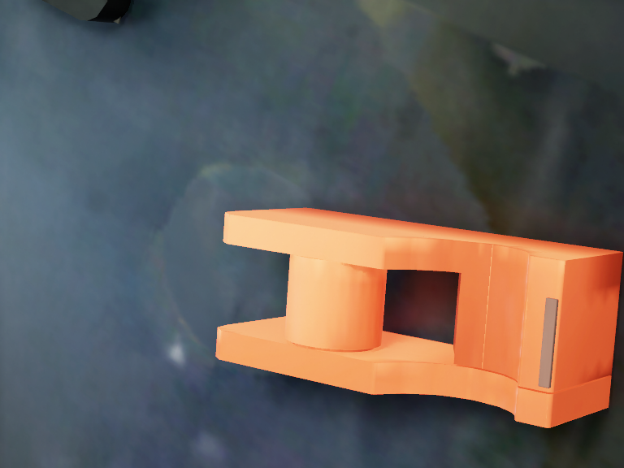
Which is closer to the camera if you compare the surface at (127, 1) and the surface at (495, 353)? the surface at (495, 353)
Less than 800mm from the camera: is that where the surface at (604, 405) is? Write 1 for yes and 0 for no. 1
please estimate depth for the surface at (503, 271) 339mm
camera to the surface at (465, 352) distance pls 346mm
